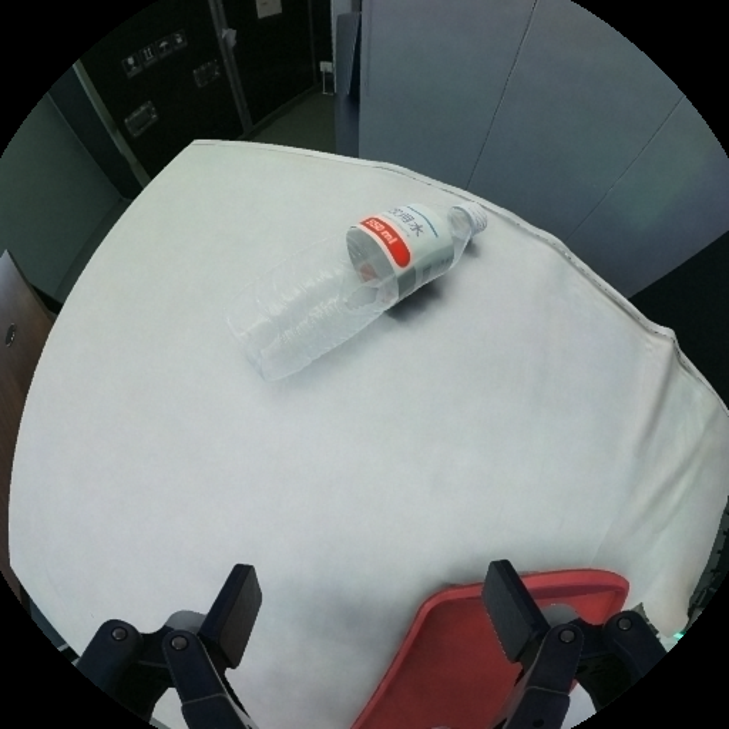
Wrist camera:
**Give me the depth of the spot at <573, 363>. Reply in plain English.**
It's 22.5 cm away.

**How far is the clear plastic bottle near <301, 305> from where the picture was taken? Reply in plain English.**
Around 16.0 cm.

**If you stretched a string from the spot at <620, 376> straight to the clear plastic bottle near <301, 305>, how long would it be? Reply in plain English.**
I'd say 32.0 cm.

**Quick one: depth of the spot at <386, 638>? Reply in plain English.**
Roughly 16.1 cm.

